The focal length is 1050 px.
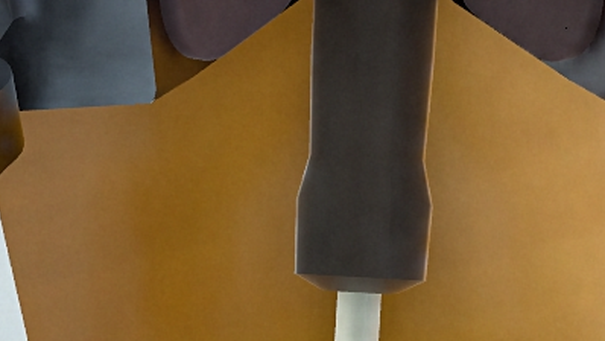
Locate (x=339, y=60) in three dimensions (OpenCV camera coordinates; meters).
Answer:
(0.005, -0.014, 0.136)

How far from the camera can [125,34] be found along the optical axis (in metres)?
0.11

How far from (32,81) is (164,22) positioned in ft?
0.05

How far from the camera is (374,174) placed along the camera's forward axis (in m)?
0.13

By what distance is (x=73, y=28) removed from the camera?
10.8 cm

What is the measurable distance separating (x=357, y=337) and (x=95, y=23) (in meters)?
0.05

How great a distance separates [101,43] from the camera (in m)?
0.11

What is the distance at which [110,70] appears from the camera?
11.1 cm

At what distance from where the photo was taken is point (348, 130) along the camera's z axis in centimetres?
13.4

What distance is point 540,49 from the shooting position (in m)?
0.12

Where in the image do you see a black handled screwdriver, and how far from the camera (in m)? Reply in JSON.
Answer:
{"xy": [364, 17], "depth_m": 0.135}

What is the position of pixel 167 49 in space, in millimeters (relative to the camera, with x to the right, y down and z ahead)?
(-14, -13, 113)

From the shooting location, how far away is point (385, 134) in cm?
13.4
